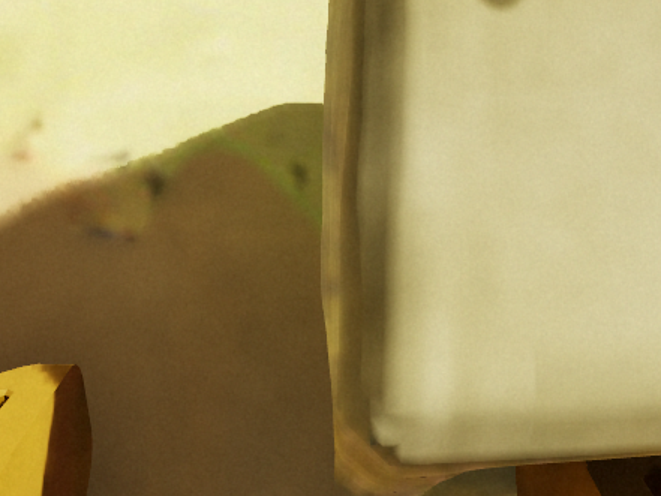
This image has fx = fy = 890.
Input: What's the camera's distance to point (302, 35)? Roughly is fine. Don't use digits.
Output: Fifteen centimetres
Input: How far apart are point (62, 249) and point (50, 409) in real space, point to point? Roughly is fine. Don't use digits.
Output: Five centimetres
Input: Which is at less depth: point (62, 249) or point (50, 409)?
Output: Point (50, 409)
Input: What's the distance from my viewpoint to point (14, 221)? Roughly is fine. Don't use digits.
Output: Thirteen centimetres
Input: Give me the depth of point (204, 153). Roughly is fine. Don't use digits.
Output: Fourteen centimetres
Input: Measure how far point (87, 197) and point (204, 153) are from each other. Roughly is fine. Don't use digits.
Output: Two centimetres
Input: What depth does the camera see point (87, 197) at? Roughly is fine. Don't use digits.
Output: Fourteen centimetres
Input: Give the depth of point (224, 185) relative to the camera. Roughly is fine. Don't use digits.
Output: Fourteen centimetres
